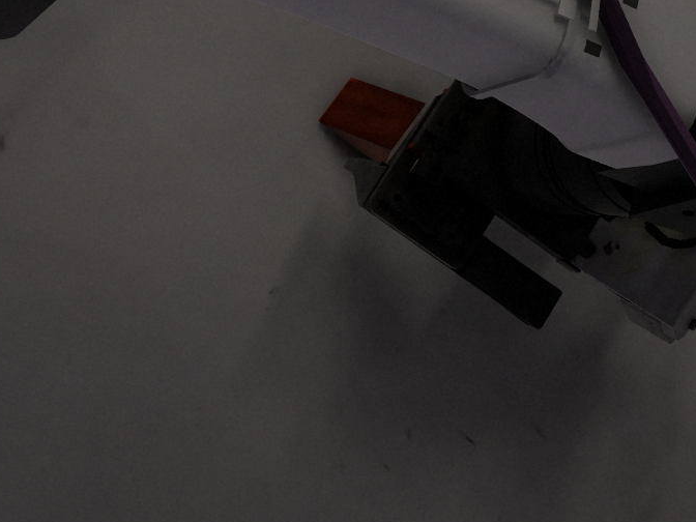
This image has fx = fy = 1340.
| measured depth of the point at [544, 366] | 688 mm. |
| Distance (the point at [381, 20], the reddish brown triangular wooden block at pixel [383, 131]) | 311 mm. |
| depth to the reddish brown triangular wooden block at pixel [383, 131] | 667 mm. |
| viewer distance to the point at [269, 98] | 702 mm. |
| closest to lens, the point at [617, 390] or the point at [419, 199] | The point at [419, 199]. |
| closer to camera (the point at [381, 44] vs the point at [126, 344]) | The point at [381, 44]. |
